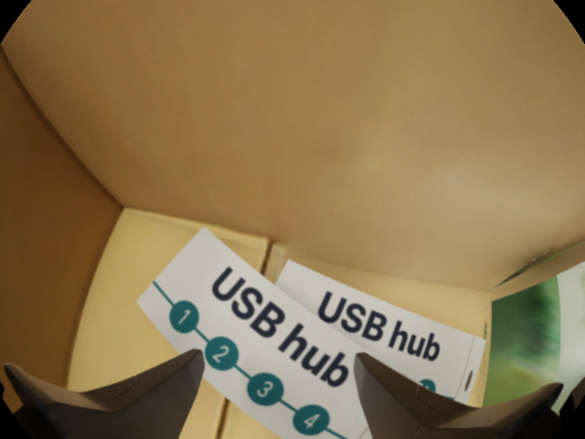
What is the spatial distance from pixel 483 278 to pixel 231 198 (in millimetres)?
192

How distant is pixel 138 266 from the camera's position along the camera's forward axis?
0.168 metres

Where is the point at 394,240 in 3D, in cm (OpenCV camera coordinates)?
(5.4, 1.1, 11.6)

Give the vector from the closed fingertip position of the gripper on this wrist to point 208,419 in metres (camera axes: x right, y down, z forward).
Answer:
(-0.053, 0.078, 0.029)

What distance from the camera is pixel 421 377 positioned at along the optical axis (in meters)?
0.113

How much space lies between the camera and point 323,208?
106 mm

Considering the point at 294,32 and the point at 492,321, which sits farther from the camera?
the point at 492,321

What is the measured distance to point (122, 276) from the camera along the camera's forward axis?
0.163 meters

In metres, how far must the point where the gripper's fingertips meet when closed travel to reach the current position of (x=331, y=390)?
0.041

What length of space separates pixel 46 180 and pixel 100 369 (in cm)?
15.7

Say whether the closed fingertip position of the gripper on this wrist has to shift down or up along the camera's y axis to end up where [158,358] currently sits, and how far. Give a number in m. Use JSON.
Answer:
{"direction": "down", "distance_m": 0.042}

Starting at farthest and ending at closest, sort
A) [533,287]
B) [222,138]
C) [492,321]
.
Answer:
[492,321], [533,287], [222,138]

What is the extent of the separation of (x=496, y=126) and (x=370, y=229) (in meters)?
0.075

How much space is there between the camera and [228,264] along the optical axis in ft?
0.438

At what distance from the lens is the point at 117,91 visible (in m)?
0.068

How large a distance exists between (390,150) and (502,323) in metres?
0.190

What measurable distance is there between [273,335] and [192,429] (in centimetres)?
10.9

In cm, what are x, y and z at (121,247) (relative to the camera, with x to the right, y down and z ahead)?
(-15.8, 2.6, 17.6)

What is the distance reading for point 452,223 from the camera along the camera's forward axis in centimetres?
9.1

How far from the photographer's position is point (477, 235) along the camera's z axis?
0.099 meters

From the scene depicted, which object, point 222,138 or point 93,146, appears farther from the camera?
point 93,146

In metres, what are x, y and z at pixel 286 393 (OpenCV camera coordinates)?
(-0.003, 0.091, 0.099)

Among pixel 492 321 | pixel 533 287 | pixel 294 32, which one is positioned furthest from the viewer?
pixel 492 321

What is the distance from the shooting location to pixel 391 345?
0.125 metres

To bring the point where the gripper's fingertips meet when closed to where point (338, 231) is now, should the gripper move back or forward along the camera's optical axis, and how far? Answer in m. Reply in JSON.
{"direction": "forward", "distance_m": 0.035}

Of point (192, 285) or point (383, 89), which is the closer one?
point (383, 89)

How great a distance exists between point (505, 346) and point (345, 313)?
0.479 ft
